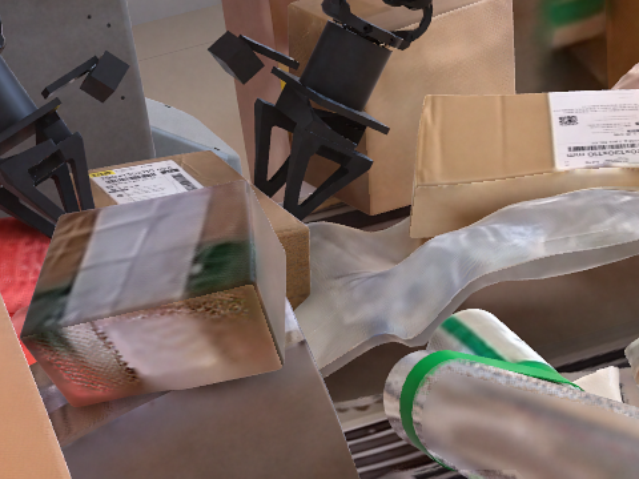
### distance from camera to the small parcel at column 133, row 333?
86.9 cm

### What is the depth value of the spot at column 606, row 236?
103.5 cm

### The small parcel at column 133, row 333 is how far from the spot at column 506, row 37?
61.3 cm

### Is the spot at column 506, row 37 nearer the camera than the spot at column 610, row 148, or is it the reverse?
The spot at column 610, row 148

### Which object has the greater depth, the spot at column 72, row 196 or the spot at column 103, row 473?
The spot at column 72, row 196

